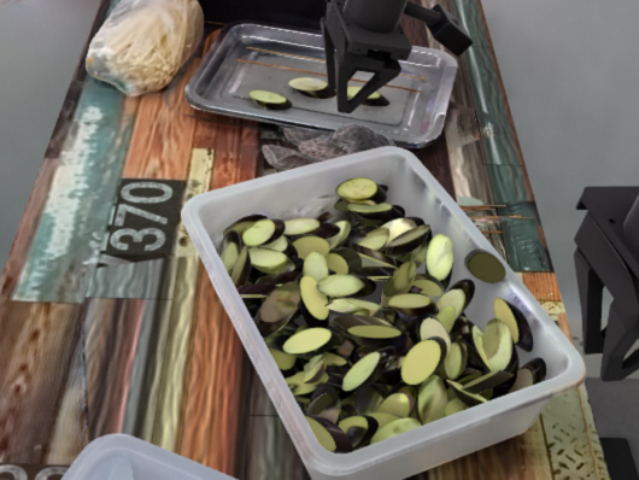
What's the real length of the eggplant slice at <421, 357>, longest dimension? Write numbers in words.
Forty-nine millimetres
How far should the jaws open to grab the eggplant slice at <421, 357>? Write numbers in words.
Twenty-nine millimetres
